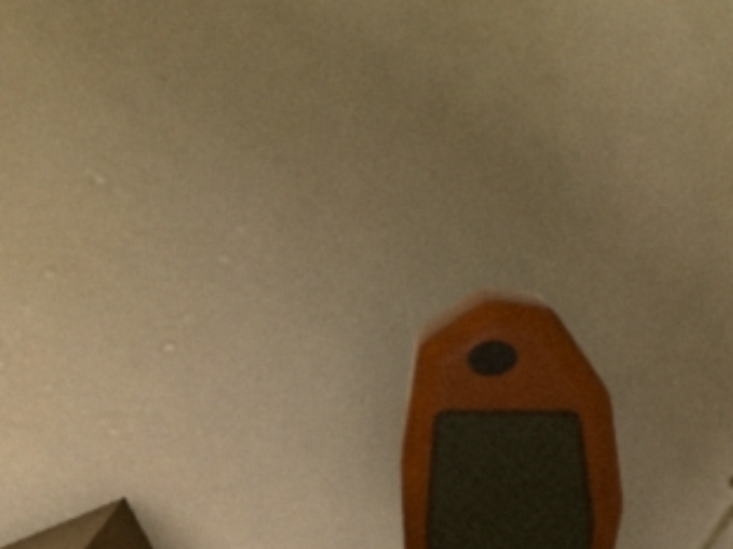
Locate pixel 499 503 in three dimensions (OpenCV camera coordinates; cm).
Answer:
(2.0, 3.4, 12.8)

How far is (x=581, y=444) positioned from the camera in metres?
0.126

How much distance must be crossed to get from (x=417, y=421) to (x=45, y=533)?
5.60 inches

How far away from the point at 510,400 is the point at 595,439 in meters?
0.014

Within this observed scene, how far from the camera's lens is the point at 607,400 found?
0.414 feet

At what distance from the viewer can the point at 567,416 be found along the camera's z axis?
0.410ft

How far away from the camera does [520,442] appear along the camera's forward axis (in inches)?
4.96

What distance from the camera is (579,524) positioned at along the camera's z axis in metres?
0.128

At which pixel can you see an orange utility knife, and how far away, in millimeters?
(499, 395), 125 millimeters

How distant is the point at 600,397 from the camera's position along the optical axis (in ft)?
0.411

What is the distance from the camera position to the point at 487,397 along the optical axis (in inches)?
4.92

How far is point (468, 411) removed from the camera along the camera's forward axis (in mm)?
126

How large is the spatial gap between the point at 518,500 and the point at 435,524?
0.013 metres

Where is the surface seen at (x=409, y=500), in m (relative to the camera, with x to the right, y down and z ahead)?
(0.007, 0.033, 0.130)
